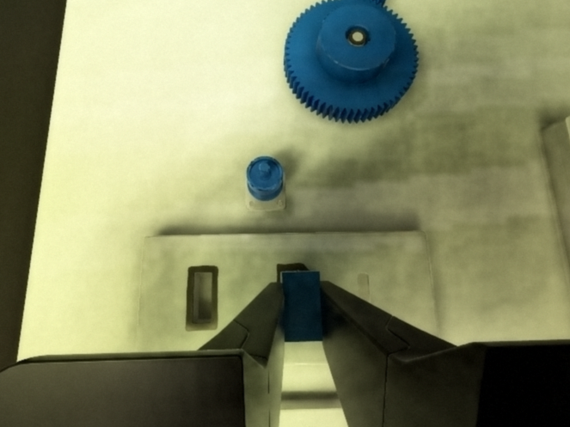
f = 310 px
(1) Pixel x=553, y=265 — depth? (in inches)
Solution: 5.6
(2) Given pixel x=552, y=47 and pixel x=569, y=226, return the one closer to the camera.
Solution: pixel x=569, y=226
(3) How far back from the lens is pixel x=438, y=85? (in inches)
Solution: 6.1
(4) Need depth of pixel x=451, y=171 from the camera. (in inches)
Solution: 5.8
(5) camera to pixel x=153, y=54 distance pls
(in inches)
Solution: 5.9
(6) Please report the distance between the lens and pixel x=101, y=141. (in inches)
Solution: 5.5
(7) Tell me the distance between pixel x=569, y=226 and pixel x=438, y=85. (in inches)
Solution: 3.3
